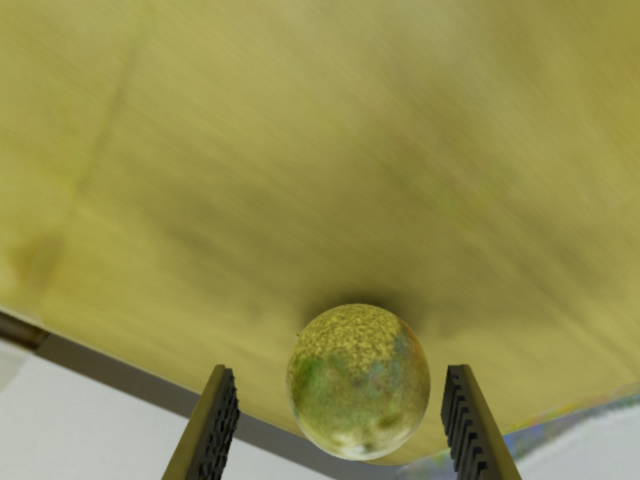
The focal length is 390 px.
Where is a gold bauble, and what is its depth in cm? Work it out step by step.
Location: (361, 354)
Edge pixels: (285, 382), (430, 382)
Apparent size = 430 − 285 = 145 px
Actual size ≈ 4.7 cm
Depth = focal length × actual size / apparent size = 390 × 4.7 / 145 = 12.6 cm
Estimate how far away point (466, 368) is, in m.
0.126
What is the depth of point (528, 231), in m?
0.121
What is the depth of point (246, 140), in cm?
10.9
